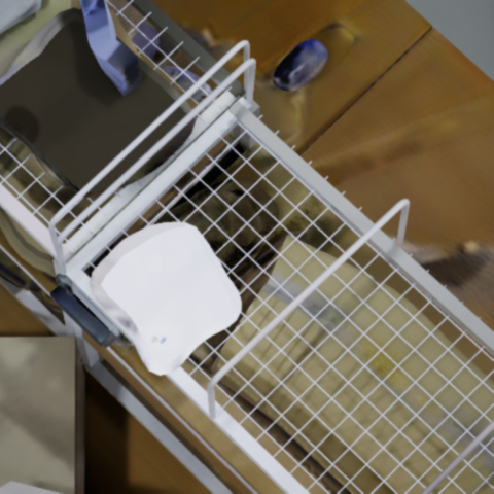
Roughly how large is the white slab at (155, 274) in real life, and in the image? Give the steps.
Physical size: about 22.3 cm
Edge pixels: (127, 236), (203, 340)
Size in the image = sqrt((203 - 127)^2 + (340 - 236)^2) = 129 px
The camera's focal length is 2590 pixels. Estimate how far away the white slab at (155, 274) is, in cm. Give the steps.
Depth = focal length * physical size / size in the image = 2590 * 22.3 / 129 = 447.7 cm
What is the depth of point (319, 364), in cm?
439.5
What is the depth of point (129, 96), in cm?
445.0
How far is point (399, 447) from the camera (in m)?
4.36
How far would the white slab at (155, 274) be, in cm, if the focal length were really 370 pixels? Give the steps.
Depth = focal length * physical size / size in the image = 370 * 22.3 / 129 = 64.0 cm
